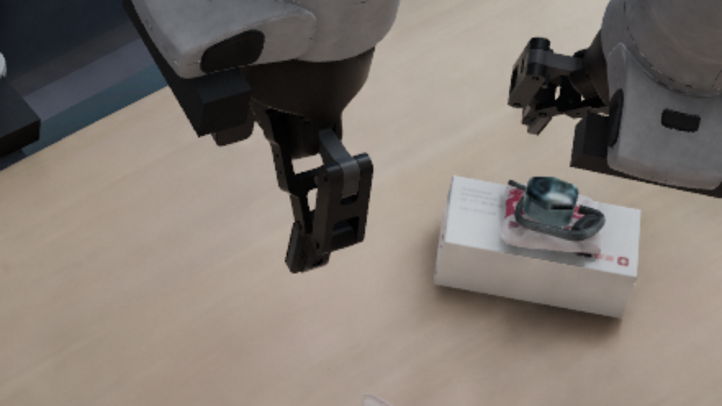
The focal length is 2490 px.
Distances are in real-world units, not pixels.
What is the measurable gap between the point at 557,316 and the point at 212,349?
234mm

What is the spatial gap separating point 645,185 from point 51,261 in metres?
0.421

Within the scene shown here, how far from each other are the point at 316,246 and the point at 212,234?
1.343 feet

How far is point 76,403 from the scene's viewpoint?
1559 millimetres

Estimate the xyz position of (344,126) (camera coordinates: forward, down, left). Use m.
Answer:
(1.738, -0.053, 0.011)

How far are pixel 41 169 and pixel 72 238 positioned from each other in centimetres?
6.2

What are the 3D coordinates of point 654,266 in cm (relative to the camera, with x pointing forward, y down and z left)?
(169.7, 4.3, -19.9)

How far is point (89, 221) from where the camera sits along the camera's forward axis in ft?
5.422

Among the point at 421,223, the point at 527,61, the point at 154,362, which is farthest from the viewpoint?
the point at 421,223

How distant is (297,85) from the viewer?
3.968 ft

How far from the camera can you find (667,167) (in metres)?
1.368

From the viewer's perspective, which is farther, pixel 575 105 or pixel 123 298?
pixel 123 298

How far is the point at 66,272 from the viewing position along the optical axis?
1623 millimetres

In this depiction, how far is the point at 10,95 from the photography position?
5.535ft

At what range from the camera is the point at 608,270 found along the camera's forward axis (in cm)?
162.8

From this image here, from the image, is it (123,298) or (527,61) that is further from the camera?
(123,298)

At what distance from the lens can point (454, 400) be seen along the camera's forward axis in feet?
5.255
